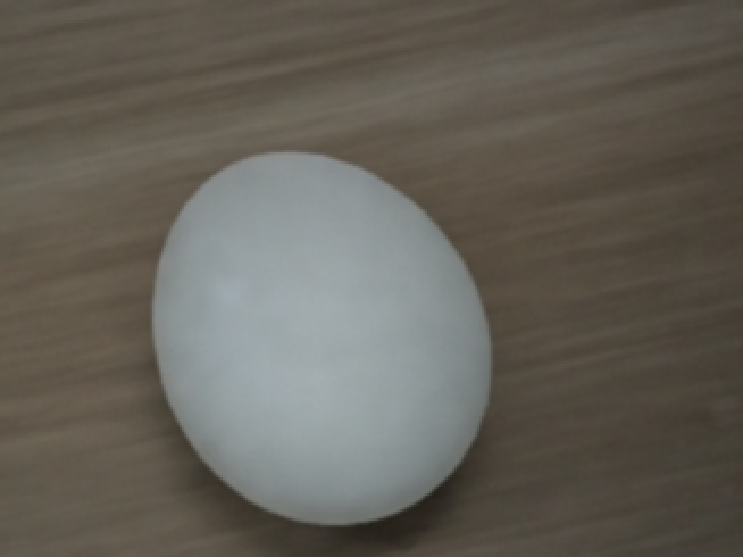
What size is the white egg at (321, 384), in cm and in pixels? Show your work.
True size ≈ 5.0 cm
Edge pixels: (321, 154), (321, 525)
Size in the image = 525 − 154 = 371 px
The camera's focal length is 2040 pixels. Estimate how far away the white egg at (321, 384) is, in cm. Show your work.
Depth = focal length × true size ÷ size in the image = 2040 × 5.0 ÷ 371 = 27.5 cm
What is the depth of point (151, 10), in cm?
33.3
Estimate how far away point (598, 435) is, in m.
0.29
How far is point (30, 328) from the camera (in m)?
0.31
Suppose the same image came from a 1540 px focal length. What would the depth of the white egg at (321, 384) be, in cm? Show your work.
Depth = focal length × true size ÷ size in the image = 1540 × 5.0 ÷ 371 = 20.8 cm
